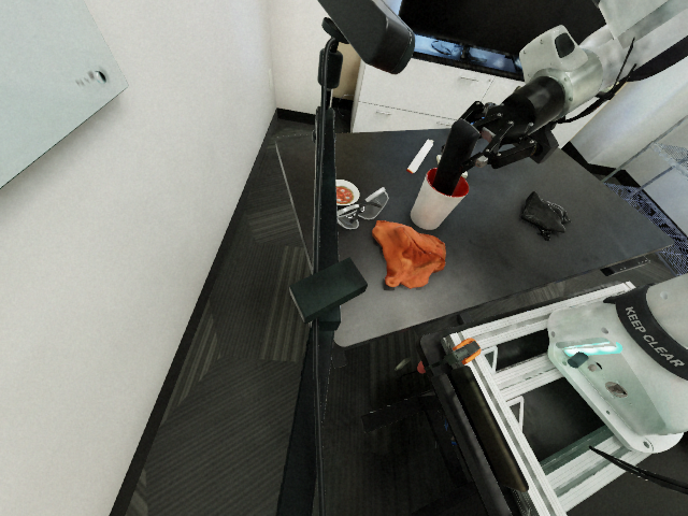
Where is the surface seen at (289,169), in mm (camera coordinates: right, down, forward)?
(-138, -225, 598)

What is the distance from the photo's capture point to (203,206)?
1069 millimetres

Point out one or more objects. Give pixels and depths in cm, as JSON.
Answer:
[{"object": "black cloth bag", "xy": [539, 209], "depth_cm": 62.0}, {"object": "clear safety glasses", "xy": [375, 200], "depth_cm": 55.2}, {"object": "orange cloth", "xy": [409, 246], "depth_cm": 47.7}]

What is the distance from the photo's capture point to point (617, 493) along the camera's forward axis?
358 mm

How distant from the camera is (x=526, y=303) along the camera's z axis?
1.501m

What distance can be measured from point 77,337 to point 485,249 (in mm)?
983

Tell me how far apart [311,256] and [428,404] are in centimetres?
87.2

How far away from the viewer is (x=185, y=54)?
0.824 meters

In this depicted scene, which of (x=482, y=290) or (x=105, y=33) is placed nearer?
(x=482, y=290)

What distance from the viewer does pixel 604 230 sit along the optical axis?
639 mm

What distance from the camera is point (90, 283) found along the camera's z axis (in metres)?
0.580

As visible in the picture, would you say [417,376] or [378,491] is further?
[417,376]

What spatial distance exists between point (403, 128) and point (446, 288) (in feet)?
6.385

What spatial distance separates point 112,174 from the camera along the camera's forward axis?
0.603 m

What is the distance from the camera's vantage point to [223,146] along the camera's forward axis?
1.186m

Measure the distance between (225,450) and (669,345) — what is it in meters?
1.258

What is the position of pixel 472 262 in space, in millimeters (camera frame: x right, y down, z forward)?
(280, 11, 514)

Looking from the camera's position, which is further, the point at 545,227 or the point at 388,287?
the point at 545,227
